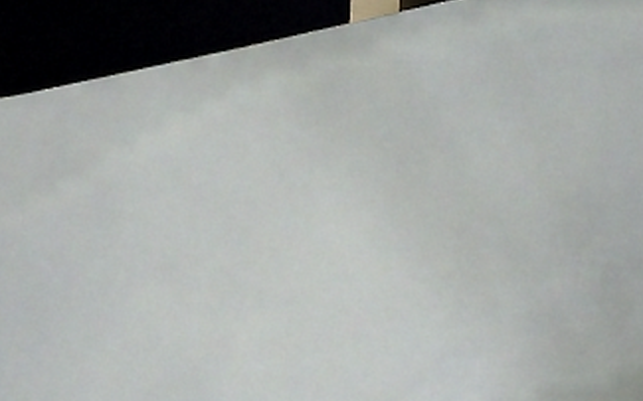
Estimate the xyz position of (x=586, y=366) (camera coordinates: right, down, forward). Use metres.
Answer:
(0.033, 0.021, 0.188)

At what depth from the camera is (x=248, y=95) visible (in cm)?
22.9

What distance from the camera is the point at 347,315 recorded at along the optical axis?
20.7cm

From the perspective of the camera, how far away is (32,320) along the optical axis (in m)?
0.234

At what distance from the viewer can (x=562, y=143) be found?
201 mm

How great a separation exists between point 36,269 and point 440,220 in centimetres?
6.8

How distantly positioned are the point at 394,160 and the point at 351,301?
0.021 metres

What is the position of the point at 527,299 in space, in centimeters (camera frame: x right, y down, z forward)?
(2.7, 1.3, 19.5)

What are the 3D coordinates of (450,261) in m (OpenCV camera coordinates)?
(0.017, 0.008, 0.203)

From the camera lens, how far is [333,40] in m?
0.225

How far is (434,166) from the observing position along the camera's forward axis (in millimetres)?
209

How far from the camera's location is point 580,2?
0.207m

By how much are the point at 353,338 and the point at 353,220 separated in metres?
0.017

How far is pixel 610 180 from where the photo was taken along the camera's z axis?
7.69 inches

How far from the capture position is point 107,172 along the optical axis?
23.7 cm
